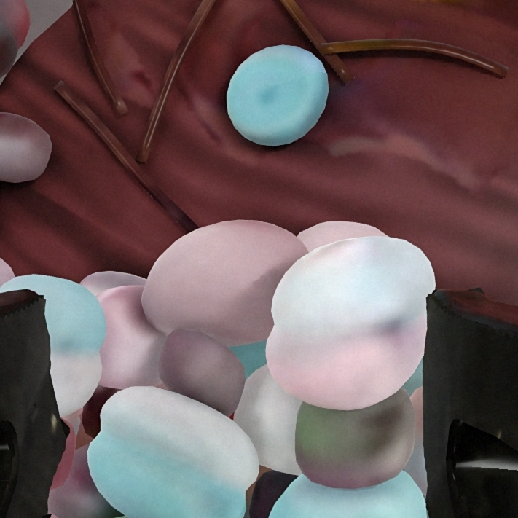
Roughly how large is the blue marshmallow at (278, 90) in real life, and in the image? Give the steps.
True size ≈ 2.8 cm
Edge pixels: (253, 141), (300, 48)
Size in pixels = √((300 - 253)² + (141 - 48)²) = 104 px
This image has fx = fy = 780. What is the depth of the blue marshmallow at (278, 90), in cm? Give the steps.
Distance from the camera = focal length × true size / size in pixels = 780 × 2.8 / 104 = 21.0 cm
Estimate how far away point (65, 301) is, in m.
0.143
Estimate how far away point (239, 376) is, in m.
0.147
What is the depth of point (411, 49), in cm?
21.8
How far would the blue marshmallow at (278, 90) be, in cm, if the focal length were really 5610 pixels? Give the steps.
Distance from the camera = focal length × true size / size in pixels = 5610 × 2.8 / 104 = 151.0 cm
